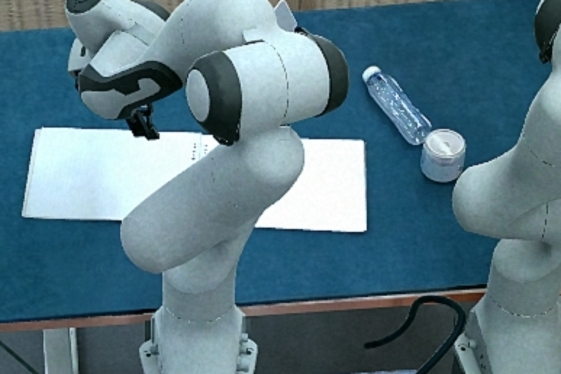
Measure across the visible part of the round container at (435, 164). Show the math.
Physical size ≈ 7.2 cm
Edge pixels: (420, 162), (462, 168)
Apparent size = √((462 - 420)² + (168 - 162)²) = 42 px
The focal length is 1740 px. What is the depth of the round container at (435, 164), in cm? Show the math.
Distance = focal length × physical size / apparent size = 1740 × 7.2 / 42 = 298.3 cm
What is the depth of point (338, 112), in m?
3.137
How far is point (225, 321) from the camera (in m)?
2.647
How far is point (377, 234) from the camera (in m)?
2.938
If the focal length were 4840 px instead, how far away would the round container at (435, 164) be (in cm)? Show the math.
Distance = focal length × physical size / apparent size = 4840 × 7.2 / 42 = 829.7 cm
